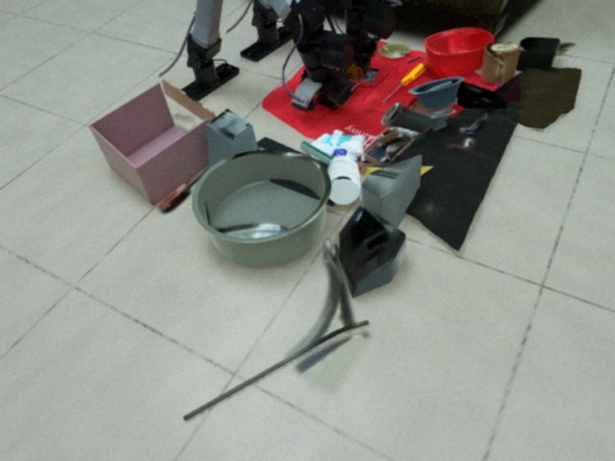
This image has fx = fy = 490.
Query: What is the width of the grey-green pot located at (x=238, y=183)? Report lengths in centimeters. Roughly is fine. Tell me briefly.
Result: That'd be about 26 centimetres.
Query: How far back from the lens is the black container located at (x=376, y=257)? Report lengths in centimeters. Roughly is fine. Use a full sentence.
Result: The camera is 90 centimetres from the black container located at (x=376, y=257).
